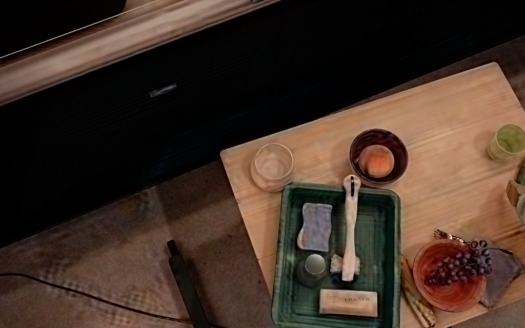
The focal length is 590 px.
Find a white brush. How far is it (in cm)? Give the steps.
Location: (347, 268)
Edges: (343, 284), (355, 175)
Size in the image = √((355 - 343)² + (284 - 175)²) = 110 px
Actual size ≈ 25.4 cm
Distance from the camera = focal length · actual size / size in the image = 590 · 25.4 / 110 = 136.2 cm
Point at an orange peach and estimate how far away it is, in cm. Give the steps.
Location: (373, 164)
Edges: (358, 161), (394, 161)
Size in the image = 394 - 358 = 36 px
Actual size ≈ 8.5 cm
Distance from the camera = focal length · actual size / size in the image = 590 · 8.5 / 36 = 139.3 cm
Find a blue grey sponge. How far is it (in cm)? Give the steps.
Location: (316, 224)
Edges: (312, 252), (317, 203)
Size in the image = √((317 - 312)² + (252 - 203)²) = 49 px
Actual size ≈ 11.7 cm
Distance from the camera = focal length · actual size / size in the image = 590 · 11.7 / 49 = 140.9 cm
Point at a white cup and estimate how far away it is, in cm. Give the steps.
Location: (272, 158)
Edges: (256, 184), (290, 151)
Size in the image = √((290 - 256)² + (184 - 151)²) = 47 px
Actual size ≈ 11.9 cm
Distance from the camera = focal length · actual size / size in the image = 590 · 11.9 / 47 = 149.4 cm
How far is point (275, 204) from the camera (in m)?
1.455
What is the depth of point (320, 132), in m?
1.524
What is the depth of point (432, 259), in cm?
139.7
